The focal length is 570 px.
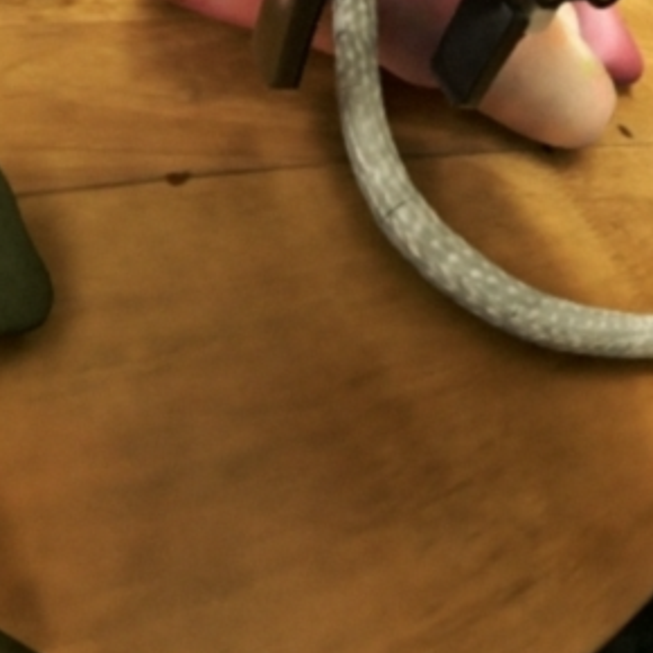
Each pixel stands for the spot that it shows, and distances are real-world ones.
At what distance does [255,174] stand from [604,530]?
0.127m

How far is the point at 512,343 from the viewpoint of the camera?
14.3cm

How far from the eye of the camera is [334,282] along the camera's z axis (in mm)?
133

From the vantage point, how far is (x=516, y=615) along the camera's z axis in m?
0.106

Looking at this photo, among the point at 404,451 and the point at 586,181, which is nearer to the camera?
the point at 404,451

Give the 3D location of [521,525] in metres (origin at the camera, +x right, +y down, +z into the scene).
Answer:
(0.043, 0.045, 0.117)

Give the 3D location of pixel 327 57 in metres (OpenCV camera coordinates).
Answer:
(0.002, -0.094, 0.184)

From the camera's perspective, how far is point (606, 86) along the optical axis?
178mm

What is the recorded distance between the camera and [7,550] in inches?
3.18

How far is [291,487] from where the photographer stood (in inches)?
4.15

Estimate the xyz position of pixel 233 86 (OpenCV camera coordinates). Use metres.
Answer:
(-0.027, -0.072, 0.158)

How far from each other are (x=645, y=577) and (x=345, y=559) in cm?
8.1

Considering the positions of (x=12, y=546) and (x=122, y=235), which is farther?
(x=122, y=235)

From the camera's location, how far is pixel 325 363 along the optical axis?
4.79 inches

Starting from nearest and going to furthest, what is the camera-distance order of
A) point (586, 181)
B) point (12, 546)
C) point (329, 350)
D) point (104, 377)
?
point (12, 546)
point (104, 377)
point (329, 350)
point (586, 181)

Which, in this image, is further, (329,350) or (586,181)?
(586,181)

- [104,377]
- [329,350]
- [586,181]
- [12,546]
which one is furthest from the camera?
[586,181]

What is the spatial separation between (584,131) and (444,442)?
0.432 ft

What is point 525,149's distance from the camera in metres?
0.196

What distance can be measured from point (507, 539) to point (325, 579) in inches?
1.65

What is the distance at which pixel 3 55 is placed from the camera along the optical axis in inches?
5.27

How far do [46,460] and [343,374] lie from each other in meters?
0.062

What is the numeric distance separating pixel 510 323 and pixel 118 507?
0.097 m
